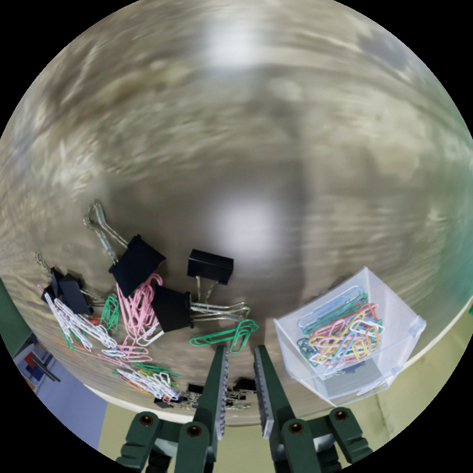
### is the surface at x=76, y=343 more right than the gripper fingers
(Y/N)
N

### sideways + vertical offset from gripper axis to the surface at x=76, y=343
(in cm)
left 20.9 cm / down 4.5 cm

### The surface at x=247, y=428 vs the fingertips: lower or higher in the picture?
lower

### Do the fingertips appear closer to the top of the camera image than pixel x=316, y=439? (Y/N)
Y

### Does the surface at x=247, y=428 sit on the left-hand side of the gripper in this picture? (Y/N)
N

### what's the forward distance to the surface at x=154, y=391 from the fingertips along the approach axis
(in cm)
~3.2 cm

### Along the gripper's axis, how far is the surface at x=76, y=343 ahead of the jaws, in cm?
~2.0 cm

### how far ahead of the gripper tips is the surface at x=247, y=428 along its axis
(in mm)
~160 mm

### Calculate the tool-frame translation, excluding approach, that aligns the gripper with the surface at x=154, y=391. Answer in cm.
left 10.2 cm / down 9.5 cm

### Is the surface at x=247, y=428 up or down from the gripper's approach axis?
down

